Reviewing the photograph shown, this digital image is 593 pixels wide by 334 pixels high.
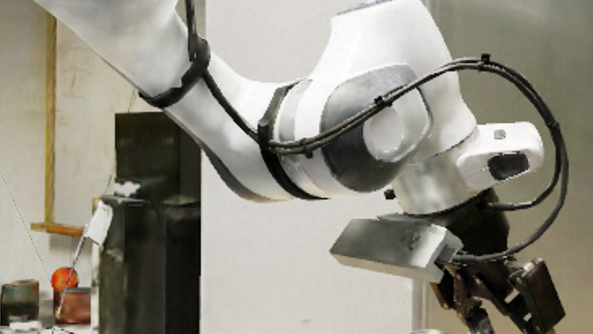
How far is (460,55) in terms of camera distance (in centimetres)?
111.4

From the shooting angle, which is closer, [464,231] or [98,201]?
[464,231]

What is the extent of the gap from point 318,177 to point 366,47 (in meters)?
0.107

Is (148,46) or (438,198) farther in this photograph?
(438,198)

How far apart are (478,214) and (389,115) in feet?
0.467

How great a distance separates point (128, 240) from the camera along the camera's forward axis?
5.862ft

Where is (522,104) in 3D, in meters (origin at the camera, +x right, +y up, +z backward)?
(0.296, 0.082, -1.214)

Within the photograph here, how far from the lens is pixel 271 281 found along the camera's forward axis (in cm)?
122.7

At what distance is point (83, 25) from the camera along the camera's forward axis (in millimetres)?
601

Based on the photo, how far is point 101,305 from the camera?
1.884 metres

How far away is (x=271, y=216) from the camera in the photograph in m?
1.224

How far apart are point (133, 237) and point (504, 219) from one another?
3.615 feet

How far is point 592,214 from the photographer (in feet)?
4.436

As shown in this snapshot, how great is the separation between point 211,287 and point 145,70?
66.6 centimetres

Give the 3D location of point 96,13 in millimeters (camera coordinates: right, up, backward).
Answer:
(-125, 96, -584)

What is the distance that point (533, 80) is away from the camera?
1.232 meters

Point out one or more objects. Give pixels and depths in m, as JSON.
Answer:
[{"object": "dark container", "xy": [26, 299], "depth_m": 2.564}]

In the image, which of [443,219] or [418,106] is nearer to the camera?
[418,106]
